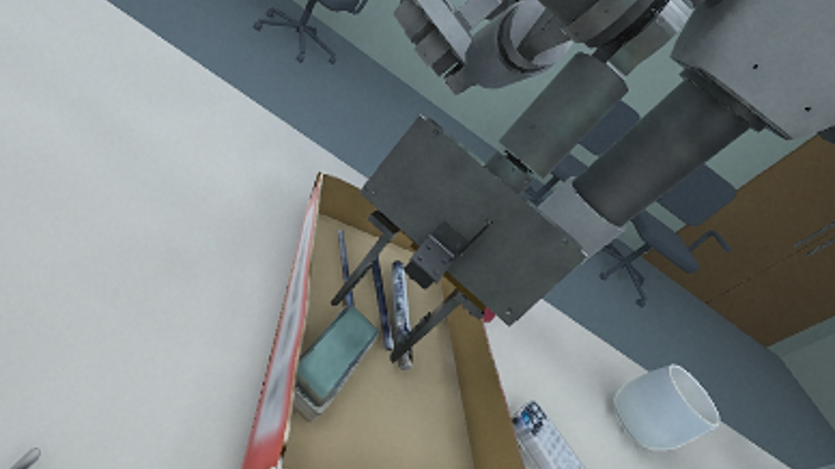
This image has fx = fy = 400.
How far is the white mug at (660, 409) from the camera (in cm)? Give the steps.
Real size ≈ 12.7 cm
Endpoints: (623, 427), (703, 390)
Size in pixels = √((703 - 623)² + (427 - 390)²) = 88 px
Distance from the camera = focal length · real size / size in pixels = 400 · 12.7 / 88 = 57.7 cm
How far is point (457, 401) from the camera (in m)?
0.45
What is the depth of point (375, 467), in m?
0.35
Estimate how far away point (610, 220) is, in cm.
82.8
